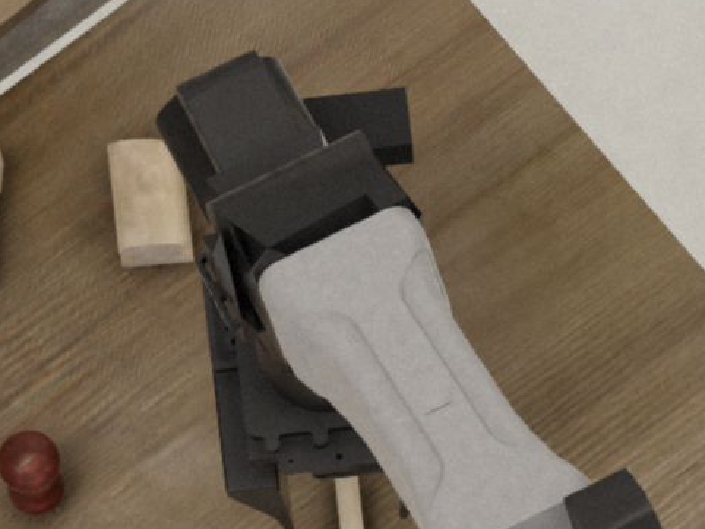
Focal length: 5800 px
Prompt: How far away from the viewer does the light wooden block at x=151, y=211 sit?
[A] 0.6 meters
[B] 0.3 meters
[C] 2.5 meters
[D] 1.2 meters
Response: C

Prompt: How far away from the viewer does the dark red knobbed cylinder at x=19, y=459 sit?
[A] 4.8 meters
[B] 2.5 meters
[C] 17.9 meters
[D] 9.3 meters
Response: B

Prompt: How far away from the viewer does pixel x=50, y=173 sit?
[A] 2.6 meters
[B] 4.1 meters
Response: A

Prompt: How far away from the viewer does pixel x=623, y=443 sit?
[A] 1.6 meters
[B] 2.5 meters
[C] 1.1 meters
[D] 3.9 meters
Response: B

